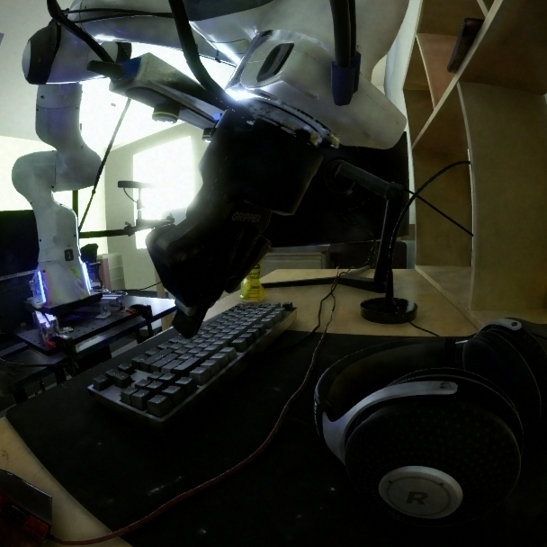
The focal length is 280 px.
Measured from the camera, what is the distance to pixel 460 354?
251 mm

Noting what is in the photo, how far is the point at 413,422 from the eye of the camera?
106 millimetres

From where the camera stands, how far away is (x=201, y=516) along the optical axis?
0.129 metres

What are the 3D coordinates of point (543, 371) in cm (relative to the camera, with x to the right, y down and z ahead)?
(19.6, 7.2, 12.3)

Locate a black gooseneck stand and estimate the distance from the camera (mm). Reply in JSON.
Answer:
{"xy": [378, 311], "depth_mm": 484}

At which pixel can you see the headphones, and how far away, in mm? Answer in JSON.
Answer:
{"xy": [412, 459], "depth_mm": 98}

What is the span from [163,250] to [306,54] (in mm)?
117

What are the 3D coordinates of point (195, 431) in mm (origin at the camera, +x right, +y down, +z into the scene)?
(-71, 147, 222)

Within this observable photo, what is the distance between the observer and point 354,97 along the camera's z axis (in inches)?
3.63

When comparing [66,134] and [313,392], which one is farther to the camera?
[66,134]

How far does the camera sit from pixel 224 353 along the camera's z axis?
314mm

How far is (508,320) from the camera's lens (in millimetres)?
170

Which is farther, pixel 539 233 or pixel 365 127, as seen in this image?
pixel 539 233

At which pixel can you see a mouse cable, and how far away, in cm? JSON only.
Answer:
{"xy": [182, 497], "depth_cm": 14.0}

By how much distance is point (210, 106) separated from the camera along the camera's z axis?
158 millimetres

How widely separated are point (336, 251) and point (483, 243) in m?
1.664

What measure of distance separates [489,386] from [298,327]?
394mm

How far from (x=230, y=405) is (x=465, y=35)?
0.615 meters

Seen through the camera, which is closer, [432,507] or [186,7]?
[432,507]

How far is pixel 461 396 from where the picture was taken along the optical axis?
105mm
